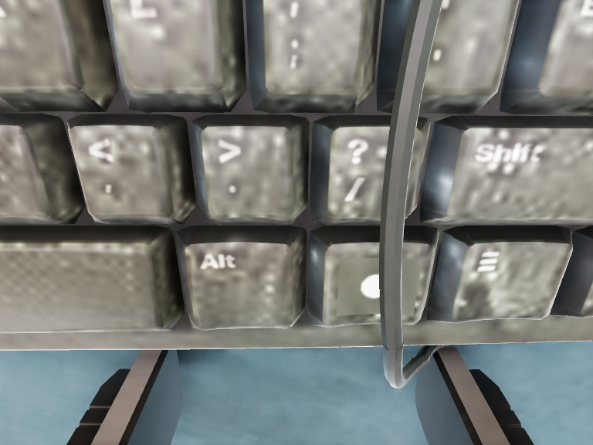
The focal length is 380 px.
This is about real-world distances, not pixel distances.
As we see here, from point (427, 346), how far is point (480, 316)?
0.018 metres

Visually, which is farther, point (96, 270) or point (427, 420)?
point (427, 420)

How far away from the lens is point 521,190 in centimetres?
5.9

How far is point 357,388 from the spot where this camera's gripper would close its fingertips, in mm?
23

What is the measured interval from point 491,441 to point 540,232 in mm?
39

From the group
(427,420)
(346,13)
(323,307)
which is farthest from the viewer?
(427,420)

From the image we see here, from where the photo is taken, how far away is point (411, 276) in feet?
0.215

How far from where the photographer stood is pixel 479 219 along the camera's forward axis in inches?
2.41

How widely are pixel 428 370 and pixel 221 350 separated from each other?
0.174 ft

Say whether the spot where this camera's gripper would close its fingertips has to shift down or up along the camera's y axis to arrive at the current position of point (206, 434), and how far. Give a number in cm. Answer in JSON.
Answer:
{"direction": "down", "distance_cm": 2.6}

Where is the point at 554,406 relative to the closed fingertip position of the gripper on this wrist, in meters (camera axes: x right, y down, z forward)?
(0.076, 0.016, 0.016)

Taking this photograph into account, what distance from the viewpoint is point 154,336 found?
0.078m

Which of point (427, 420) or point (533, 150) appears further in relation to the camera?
point (427, 420)

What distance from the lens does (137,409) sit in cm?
7.5

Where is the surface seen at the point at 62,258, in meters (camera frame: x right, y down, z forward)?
(-0.039, 0.006, 0.063)

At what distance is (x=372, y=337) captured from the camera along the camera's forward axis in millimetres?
79

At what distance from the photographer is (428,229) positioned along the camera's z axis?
0.219 ft

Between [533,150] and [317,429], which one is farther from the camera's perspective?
[317,429]

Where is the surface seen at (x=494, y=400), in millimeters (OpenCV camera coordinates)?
(43, 38, 82)

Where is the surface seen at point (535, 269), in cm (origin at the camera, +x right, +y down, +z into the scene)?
(4.1, 0.8, 6.6)

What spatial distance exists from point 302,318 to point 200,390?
0.172 feet

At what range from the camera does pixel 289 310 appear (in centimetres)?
6.9

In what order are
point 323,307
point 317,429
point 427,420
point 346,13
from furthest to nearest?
point 317,429, point 427,420, point 323,307, point 346,13

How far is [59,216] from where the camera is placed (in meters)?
0.062

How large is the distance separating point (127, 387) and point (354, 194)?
63 mm

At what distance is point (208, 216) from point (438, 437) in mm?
72

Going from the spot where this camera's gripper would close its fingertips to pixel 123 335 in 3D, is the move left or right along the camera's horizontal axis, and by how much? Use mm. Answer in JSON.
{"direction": "left", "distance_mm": 36}
